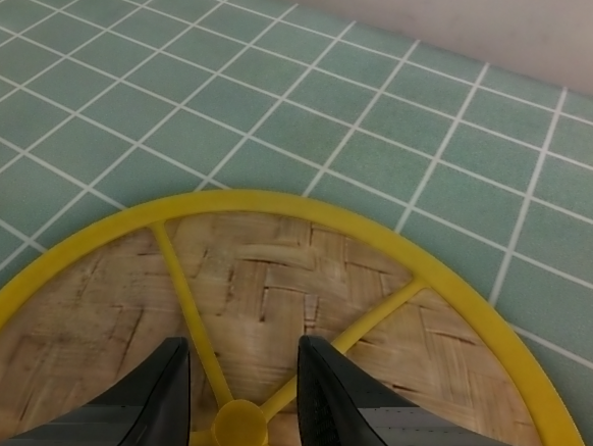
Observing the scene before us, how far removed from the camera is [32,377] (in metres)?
0.14

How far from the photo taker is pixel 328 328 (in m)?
0.16

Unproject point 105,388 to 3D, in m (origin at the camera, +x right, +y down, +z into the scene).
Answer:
(-0.060, 0.051, 0.134)

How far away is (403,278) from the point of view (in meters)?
0.19

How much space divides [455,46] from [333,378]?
0.30 m

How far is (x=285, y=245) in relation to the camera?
183 millimetres

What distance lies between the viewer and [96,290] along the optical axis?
16.1 centimetres

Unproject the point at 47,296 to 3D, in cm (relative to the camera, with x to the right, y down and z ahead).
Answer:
(-9.5, 2.8, 16.1)

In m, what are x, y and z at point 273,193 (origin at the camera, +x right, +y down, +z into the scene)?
(-0.012, -0.014, 0.208)

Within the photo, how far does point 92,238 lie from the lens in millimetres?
179

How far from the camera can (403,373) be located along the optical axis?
152 millimetres

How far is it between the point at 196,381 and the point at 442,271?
0.360 feet

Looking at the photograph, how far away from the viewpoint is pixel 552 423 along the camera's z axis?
0.16 metres

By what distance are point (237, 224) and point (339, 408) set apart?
0.402 feet

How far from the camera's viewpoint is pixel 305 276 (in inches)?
6.73
